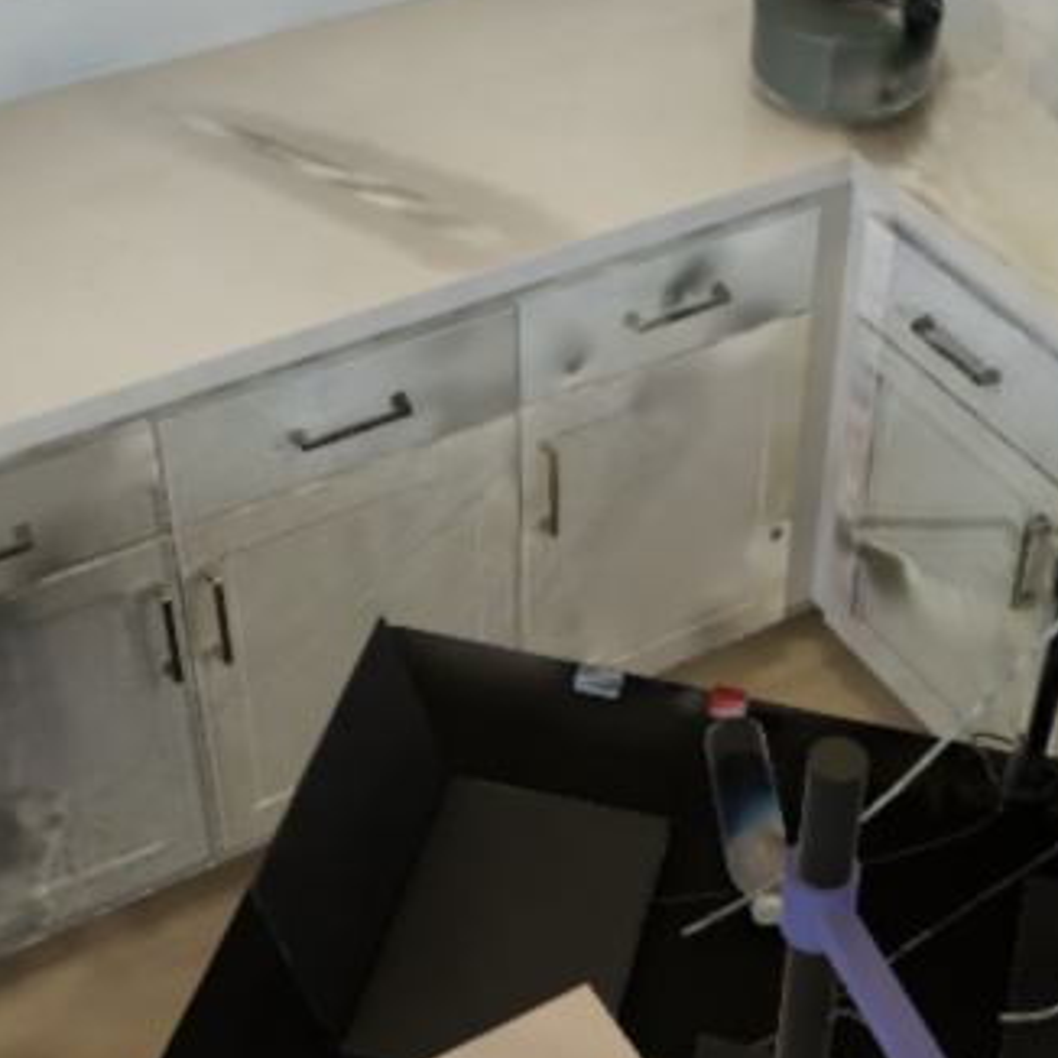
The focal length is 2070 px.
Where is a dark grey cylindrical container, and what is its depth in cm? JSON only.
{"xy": [822, 47], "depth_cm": 260.5}
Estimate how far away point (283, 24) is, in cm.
285.9
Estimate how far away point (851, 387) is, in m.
2.874
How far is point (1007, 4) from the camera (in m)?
2.979
